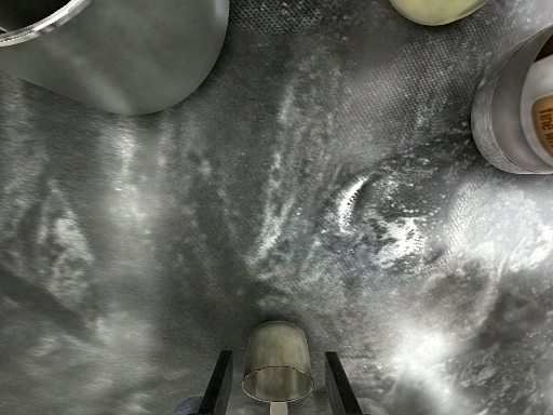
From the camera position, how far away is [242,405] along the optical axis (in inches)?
5.80

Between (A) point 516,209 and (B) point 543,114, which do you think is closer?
(B) point 543,114

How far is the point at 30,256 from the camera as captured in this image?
0.413 ft

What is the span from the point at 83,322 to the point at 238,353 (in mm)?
116

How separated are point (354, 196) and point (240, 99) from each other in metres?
0.092

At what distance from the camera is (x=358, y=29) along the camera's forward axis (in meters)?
0.103

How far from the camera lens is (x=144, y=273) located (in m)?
0.128

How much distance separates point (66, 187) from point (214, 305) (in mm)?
124

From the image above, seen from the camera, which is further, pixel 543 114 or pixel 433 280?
pixel 433 280

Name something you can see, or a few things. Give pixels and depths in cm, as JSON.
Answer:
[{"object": "measuring cup", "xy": [262, 380], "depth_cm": 12.1}]

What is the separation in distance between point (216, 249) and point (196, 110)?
8.8 centimetres

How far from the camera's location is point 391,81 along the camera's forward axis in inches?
4.22

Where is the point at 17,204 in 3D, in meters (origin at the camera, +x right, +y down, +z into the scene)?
(-0.169, -0.002, 0.120)

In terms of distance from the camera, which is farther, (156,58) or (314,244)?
(314,244)

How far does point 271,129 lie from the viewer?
0.366ft

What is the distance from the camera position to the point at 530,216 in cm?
12.1

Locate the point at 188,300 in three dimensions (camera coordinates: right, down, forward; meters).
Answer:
(-0.063, 0.067, 0.131)

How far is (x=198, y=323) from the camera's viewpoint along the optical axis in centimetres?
13.5
